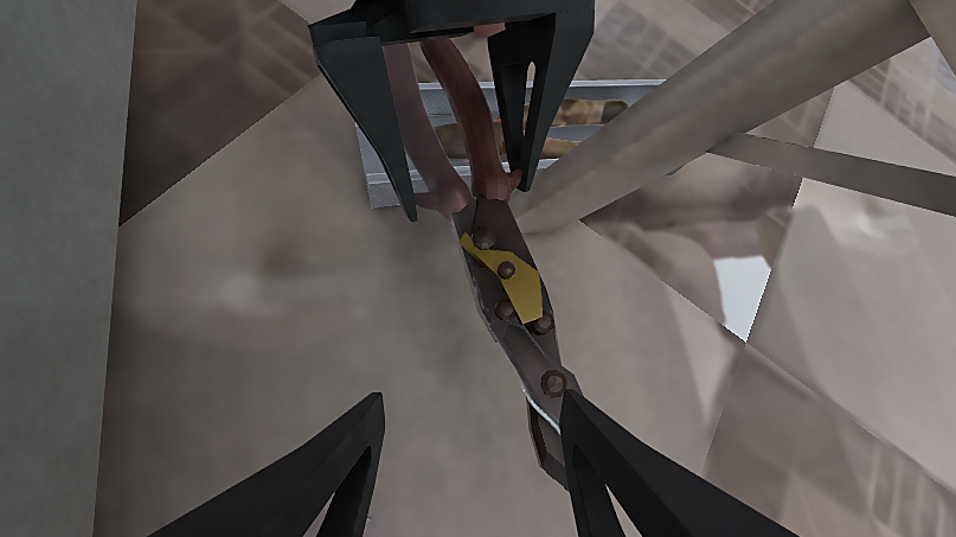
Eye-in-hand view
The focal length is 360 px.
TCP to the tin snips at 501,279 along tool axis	6.4 cm
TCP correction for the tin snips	1.2 cm right / 1.5 cm up
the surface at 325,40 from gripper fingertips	13.6 cm
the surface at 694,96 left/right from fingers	9.4 cm right
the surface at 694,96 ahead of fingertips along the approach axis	8.9 cm
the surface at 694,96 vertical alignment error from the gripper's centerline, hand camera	8.8 cm up
